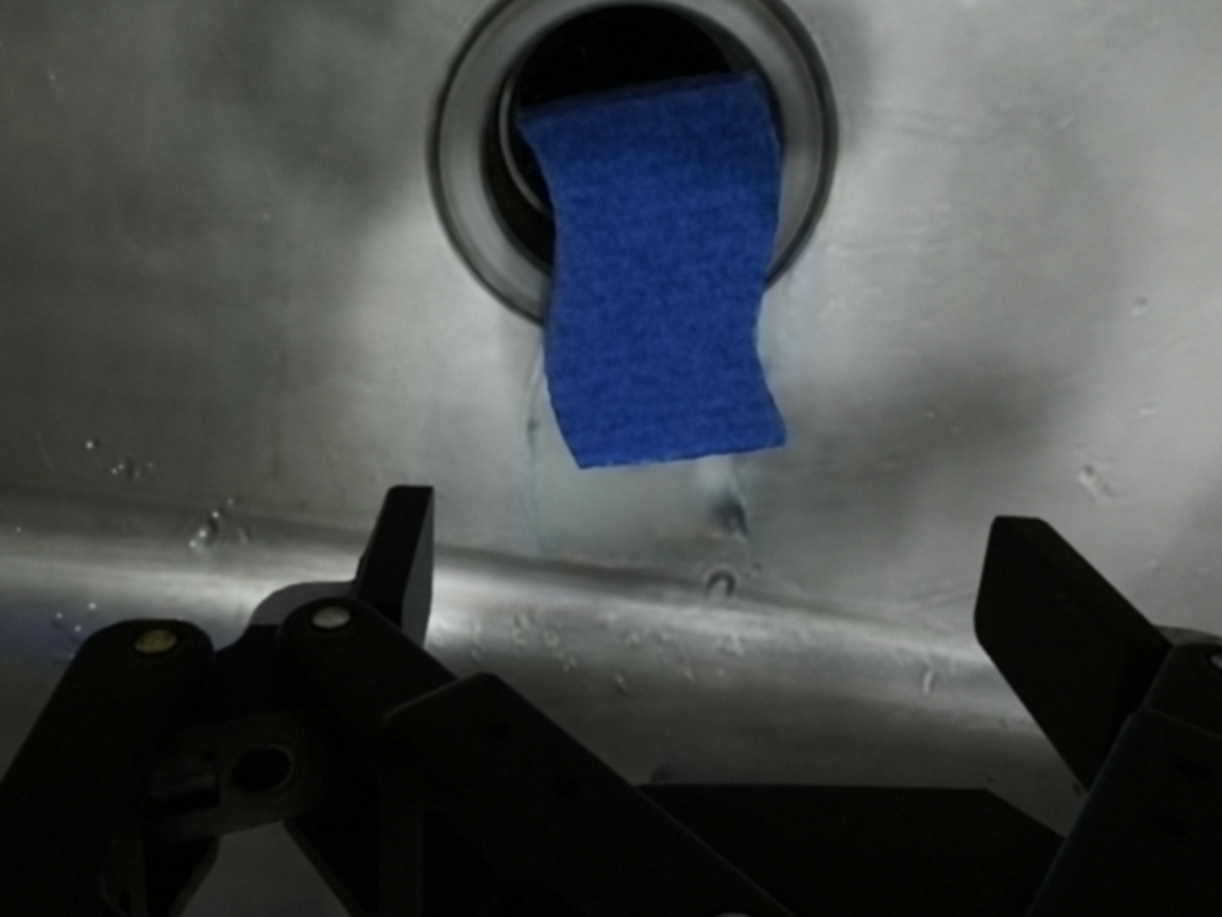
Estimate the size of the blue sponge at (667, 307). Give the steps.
Physical span ≈ 11.4 cm
Edges: (641, 82), (686, 459)
Apparent span = √((686 - 641)² + (459 - 82)²) = 380 px
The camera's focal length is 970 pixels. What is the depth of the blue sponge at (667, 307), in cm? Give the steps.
Depth = focal length · physical span / apparent span = 970 · 11.4 / 380 = 29.1 cm
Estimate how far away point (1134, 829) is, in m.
0.08
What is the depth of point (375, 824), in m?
0.11
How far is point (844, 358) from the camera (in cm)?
31.0
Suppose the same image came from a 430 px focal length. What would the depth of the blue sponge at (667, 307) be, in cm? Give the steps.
Depth = focal length · physical span / apparent span = 430 · 11.4 / 380 = 12.9 cm
